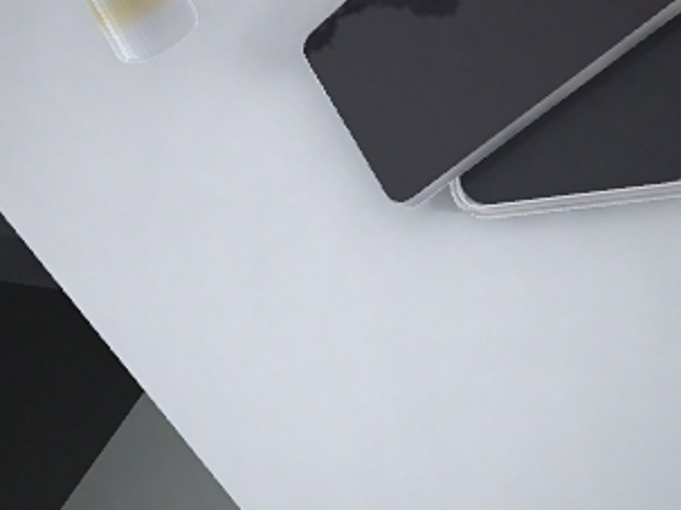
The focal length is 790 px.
Find the distance between the small bottle at x=144, y=30 and the camera.
27.1 centimetres

i need the depth for the spot at pixel x=563, y=21
23.7 centimetres

What's the spatial distance between the small bottle at x=144, y=30 and the spot at pixel x=616, y=178?
16.1 centimetres

What distance is the spot at pixel x=616, y=178 from the camera at?
23.1 centimetres

Camera distance of the spot at pixel x=419, y=178?
25.1 centimetres

Depth to the spot at pixel x=556, y=79, please.
23.6 centimetres

